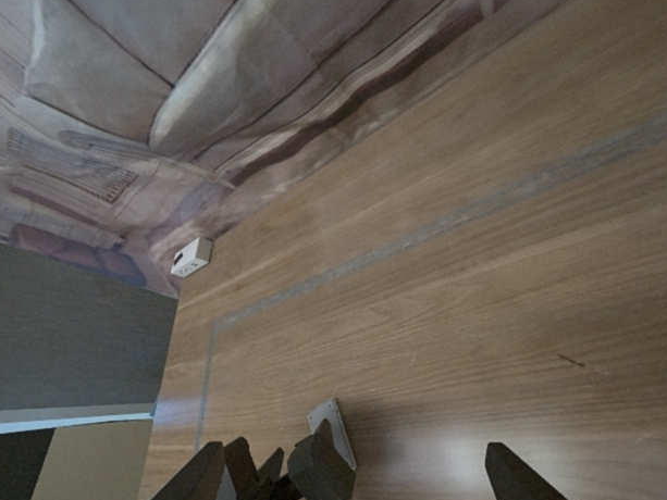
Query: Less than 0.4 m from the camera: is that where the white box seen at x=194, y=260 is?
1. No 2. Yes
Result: 1. No
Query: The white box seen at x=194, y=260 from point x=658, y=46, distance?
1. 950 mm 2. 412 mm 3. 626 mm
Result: 1. 950 mm
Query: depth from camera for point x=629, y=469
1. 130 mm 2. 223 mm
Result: 2. 223 mm
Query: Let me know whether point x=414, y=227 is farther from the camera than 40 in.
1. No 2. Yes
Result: 1. No
